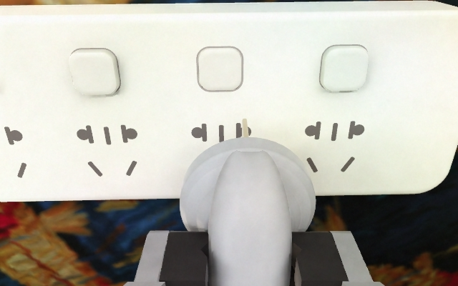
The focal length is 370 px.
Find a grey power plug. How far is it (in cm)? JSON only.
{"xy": [238, 199], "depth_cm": 8.2}
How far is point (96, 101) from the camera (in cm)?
13.1
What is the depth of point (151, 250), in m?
0.08
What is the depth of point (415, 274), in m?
0.21
